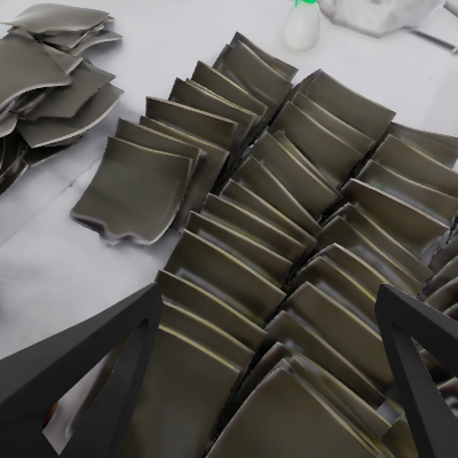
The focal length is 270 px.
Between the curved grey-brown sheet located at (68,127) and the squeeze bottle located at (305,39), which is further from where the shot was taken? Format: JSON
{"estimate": "squeeze bottle"}

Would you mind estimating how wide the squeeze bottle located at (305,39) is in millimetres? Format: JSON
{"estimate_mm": 70}

